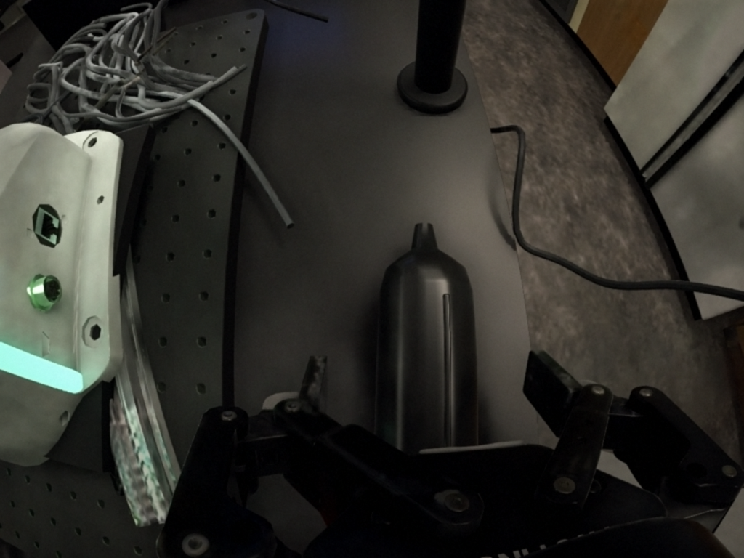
### Is pixel (465, 221) found on the right side of the jaws from the camera's view? Yes or no?
Yes.

### Is pixel (91, 202) found on the right side of the jaws from the camera's view? Yes or no?
No.

### Is pixel (192, 52) found on the right side of the jaws from the camera's view? Yes or no?
No.

### Along the approach direction, how far must the gripper still advance to reach pixel (192, 52)? Measure in centimetres.
15.3 centimeters.

### How far up or down in the gripper frame must the TCP shift to be aligned with pixel (192, 52)? Measure in centimetres.
20.1 centimeters up.

